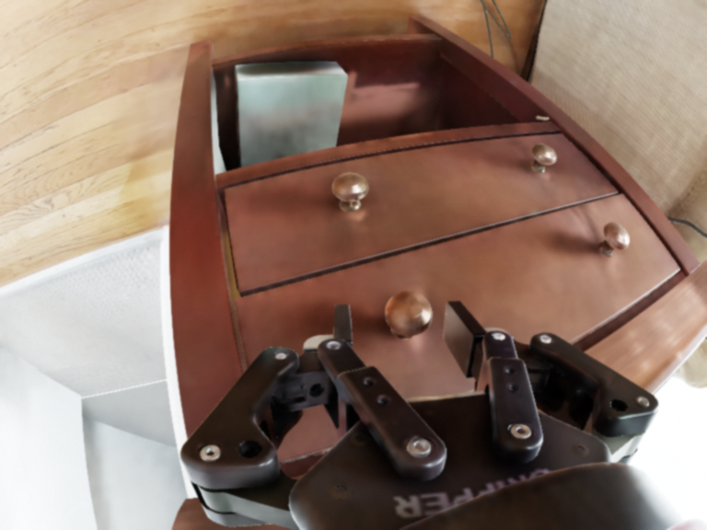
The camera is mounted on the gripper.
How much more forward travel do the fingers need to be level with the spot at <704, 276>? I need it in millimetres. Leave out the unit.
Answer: 21
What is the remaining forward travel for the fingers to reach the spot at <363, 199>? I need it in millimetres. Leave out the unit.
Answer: 104
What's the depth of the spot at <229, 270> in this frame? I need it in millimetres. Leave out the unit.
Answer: 233
